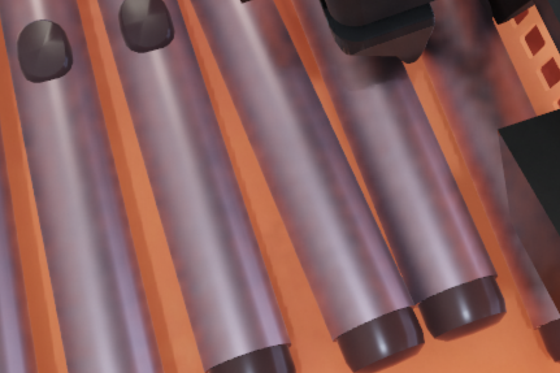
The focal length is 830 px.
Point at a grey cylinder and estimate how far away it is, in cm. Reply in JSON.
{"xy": [207, 233], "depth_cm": 20.7}
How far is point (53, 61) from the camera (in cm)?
22.4
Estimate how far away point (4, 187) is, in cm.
21.9
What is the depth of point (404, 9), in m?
0.166
